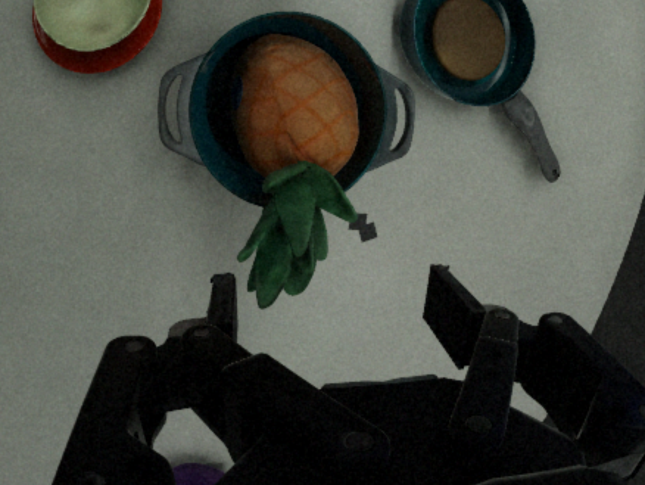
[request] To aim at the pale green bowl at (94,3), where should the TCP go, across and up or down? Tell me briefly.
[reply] 14.3 cm to the left and 14.5 cm up, roughly.
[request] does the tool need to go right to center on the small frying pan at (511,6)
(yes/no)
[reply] Yes
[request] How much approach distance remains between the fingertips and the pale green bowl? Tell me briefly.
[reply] 15.5 cm forward.
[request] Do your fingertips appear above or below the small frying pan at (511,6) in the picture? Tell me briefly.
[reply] In the picture, the fingertips are below the small frying pan at (511,6).
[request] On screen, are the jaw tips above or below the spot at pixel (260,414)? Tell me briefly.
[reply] The jaw tips appear above the spot at pixel (260,414) in the picture.
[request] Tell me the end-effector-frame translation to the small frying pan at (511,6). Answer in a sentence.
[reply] Using the gripper's own axes, the move from the fingertips to the small frying pan at (511,6) is 18.2 cm to the right, 15.9 cm up and 16.5 cm forward.
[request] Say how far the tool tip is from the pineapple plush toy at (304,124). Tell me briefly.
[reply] 9.4 cm away.
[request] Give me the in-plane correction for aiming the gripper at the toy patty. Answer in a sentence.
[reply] Translate 13.0 cm to the right and 12.8 cm up.
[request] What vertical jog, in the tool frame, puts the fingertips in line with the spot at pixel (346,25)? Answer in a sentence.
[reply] For the arm to point straight at the spot at pixel (346,25), its up/down shift in gripper coordinates is 12.5 cm up.
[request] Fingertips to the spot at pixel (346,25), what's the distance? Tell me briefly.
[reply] Around 21.5 cm to the spot at pixel (346,25).
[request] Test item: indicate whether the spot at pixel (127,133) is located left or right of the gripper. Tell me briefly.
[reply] Left, that's it.
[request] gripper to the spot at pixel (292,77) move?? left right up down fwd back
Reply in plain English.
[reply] 0.9 cm to the left, 8.3 cm up and 8.4 cm forward, relative to the hand.
